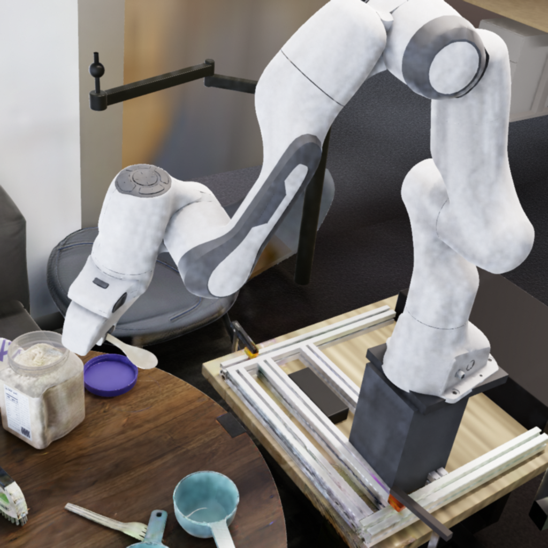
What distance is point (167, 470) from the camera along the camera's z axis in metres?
1.162

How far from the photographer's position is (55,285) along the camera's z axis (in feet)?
8.494

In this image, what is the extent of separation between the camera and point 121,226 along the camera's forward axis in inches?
38.32

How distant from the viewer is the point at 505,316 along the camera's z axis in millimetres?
1875

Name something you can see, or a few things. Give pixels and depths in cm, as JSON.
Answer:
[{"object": "purple lid", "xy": [106, 377], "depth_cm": 131.3}, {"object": "fork", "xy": [129, 526], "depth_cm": 105.9}, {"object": "wooden spoon", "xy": [150, 360], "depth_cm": 115.8}, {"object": "flat black block", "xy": [299, 377], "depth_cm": 168.9}, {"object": "large teal measuring cup", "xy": [213, 492], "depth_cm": 111.2}]

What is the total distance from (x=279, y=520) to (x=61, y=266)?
176.7 cm

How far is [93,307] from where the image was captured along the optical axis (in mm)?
1003

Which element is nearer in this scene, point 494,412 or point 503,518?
point 494,412

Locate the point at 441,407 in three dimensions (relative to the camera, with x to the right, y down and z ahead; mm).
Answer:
(296, 236, 1345)

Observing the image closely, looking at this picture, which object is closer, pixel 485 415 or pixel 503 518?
pixel 485 415

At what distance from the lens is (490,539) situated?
2452mm

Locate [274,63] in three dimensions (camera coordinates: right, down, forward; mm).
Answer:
(0, -267, 967)

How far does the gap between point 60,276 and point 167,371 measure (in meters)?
0.583

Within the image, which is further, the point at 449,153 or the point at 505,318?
the point at 505,318

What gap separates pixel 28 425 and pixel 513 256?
0.767 meters

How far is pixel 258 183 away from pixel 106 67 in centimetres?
180.2

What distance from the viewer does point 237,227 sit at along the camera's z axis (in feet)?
3.179

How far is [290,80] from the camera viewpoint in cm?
94.6
